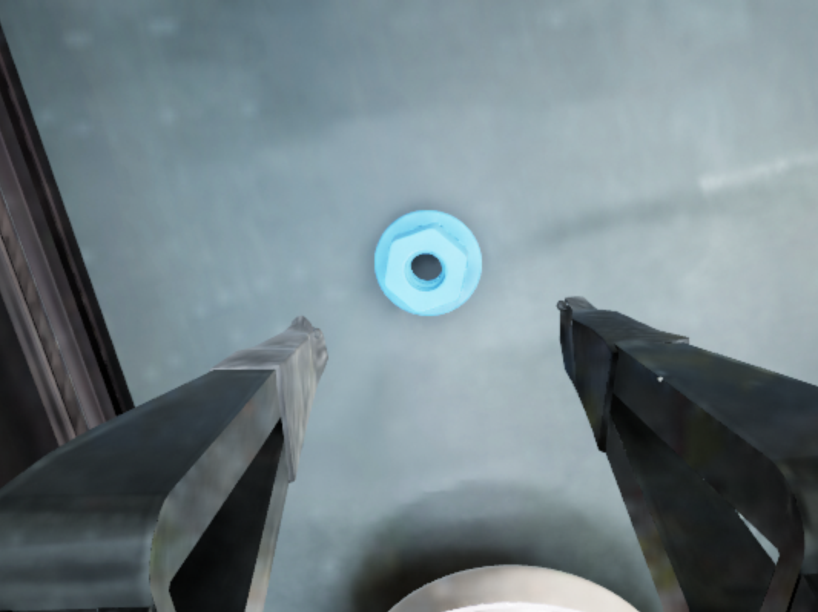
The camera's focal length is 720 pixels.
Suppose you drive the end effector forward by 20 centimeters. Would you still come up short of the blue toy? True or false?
False.
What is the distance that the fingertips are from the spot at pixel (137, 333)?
14.4 centimeters.
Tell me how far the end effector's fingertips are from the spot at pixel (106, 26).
15.5 centimeters.
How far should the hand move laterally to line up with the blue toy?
Left by 0.8 centimeters.
